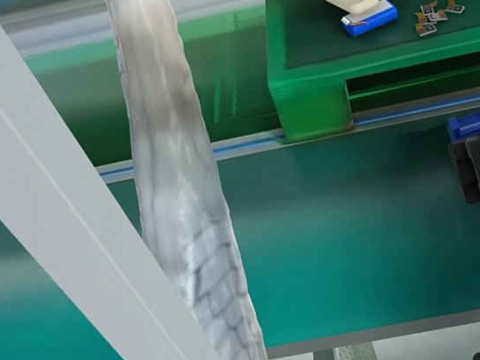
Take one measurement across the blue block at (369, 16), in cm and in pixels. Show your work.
True size ≈ 7.3 cm
Endpoints: (345, 28), (394, 6)
Apparent size = sqrt((394 - 345)^2 + (28 - 6)^2) = 54 px
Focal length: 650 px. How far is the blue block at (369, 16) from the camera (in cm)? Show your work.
Depth = focal length * true size / apparent size = 650 * 7.3 / 54 = 87.9 cm
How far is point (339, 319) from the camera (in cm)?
69.8
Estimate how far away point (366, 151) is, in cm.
86.7
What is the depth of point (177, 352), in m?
0.278
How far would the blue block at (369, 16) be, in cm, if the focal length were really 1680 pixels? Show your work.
Depth = focal length * true size / apparent size = 1680 * 7.3 / 54 = 227.1 cm
